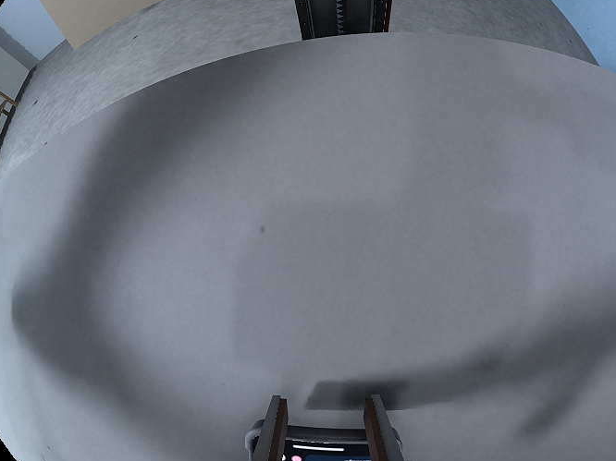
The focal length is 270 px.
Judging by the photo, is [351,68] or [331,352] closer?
[331,352]

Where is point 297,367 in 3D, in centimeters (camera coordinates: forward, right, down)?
(12.3, -0.6, 6.9)

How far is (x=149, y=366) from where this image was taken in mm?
133

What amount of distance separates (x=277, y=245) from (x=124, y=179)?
12.9cm

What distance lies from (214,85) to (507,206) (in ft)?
0.679

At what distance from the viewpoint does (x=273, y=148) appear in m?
0.146

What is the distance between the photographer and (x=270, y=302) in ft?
0.430

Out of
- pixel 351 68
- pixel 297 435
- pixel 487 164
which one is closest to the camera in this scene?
pixel 297 435

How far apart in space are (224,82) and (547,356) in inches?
10.98

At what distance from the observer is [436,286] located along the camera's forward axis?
12.1cm

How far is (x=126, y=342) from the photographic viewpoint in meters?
0.138

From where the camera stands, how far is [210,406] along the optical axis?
0.124m

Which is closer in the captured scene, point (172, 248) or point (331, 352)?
point (331, 352)

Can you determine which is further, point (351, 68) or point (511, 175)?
point (351, 68)

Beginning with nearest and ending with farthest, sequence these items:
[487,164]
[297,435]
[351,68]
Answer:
[297,435], [487,164], [351,68]

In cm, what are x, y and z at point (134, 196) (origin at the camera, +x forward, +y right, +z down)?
(15.6, -11.9, -2.2)

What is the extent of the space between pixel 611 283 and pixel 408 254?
17.2 centimetres

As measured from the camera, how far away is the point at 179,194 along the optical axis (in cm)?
15.0

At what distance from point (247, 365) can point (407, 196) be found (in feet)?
0.402

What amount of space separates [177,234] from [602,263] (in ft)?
0.940

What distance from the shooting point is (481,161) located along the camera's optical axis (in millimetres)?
128

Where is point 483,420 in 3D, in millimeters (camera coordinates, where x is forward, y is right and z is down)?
(101, 98, 111)

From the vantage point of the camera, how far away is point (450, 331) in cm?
11.6
